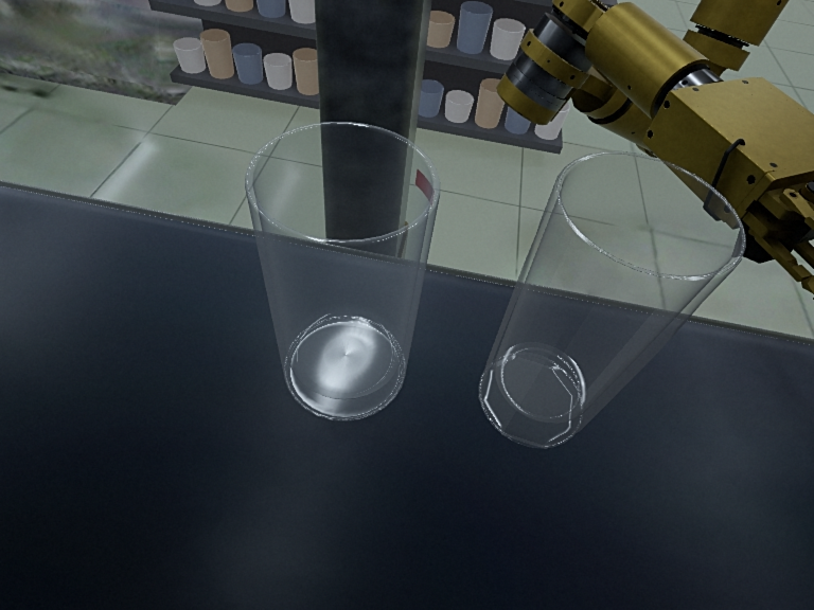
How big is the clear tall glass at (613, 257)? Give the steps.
Actual span ≈ 14.6 cm
Opposite edges: (480, 404), (691, 172)
Span in the image = √((691 - 480)² + (404 - 172)²) = 314 px
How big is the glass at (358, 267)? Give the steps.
Actual span ≈ 14.1 cm
Opposite edges: (329, 121), (387, 405)
Span in the image = √((387 - 329)² + (405 - 121)²) = 290 px
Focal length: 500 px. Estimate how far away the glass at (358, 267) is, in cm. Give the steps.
Distance from the camera = focal length × actual span / span in the image = 500 × 14.1 / 290 = 24.3 cm
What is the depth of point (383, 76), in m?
0.696
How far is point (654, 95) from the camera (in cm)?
35.9
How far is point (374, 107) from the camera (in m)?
0.735
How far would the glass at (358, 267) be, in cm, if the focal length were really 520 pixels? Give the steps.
Distance from the camera = focal length × actual span / span in the image = 520 × 14.1 / 290 = 25.3 cm
